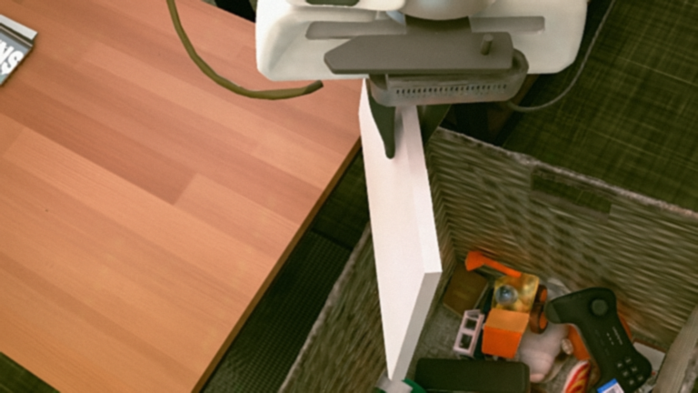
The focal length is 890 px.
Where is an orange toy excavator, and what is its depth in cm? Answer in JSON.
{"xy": [509, 310], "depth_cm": 117.3}
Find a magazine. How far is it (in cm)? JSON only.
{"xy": [391, 194], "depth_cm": 67.2}
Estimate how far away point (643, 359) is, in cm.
114.5
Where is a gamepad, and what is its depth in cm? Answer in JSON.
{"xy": [596, 319], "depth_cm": 114.9}
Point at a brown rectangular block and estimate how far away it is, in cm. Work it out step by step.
Location: (457, 294)
Edge pixels: (452, 312), (474, 271)
Size in the image = √((474 - 452)² + (312 - 271)²) = 47 px
True size ≈ 6.9 cm
Distance = focal length · true size / size in the image = 890 · 6.9 / 47 = 130.7 cm
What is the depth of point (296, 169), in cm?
92.4
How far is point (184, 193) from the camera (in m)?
0.936
